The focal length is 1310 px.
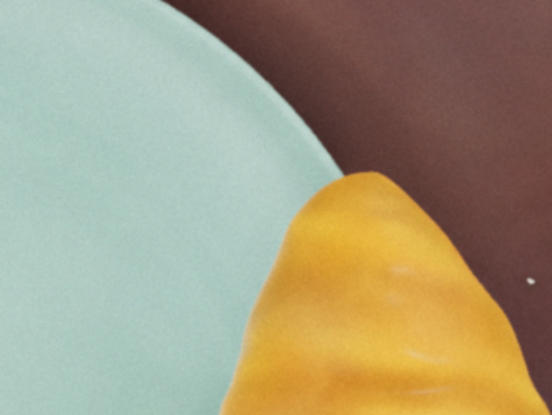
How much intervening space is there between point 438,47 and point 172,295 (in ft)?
0.288

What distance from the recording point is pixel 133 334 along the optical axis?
11.64 inches

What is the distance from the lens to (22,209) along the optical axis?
0.305 m

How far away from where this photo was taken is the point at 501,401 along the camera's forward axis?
0.219m

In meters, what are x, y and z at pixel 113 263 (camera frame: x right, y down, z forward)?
(-0.037, 0.013, 0.300)

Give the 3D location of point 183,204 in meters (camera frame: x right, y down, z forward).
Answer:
(-0.021, -0.001, 0.302)

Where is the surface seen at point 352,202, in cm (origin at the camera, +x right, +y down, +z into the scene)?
(1.4, -0.1, 23.4)

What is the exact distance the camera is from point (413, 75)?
0.314 m

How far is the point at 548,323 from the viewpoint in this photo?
0.297 meters

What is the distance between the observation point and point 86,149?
0.307m

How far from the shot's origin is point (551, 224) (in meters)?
0.303

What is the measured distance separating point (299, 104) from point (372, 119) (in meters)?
0.018

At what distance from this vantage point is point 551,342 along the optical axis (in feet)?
0.972

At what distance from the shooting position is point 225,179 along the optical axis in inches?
11.83
